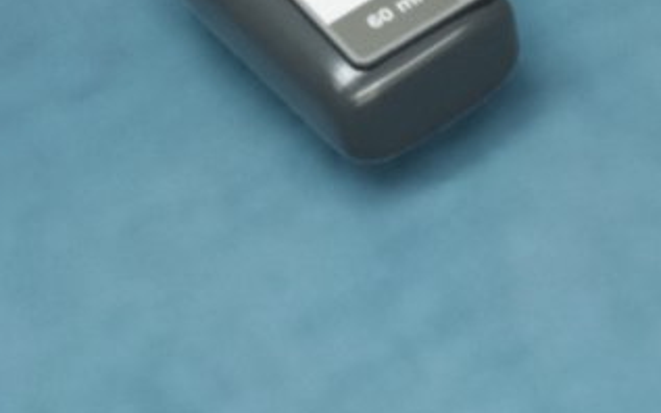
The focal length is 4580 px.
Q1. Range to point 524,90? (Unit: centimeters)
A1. about 97.9 centimetres

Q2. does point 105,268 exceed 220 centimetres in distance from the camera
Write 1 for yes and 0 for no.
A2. 0

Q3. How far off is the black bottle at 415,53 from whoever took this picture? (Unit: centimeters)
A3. about 95.3 centimetres

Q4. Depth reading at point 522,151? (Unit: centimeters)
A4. about 96.9 centimetres

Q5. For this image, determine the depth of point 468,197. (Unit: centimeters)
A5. about 96.3 centimetres

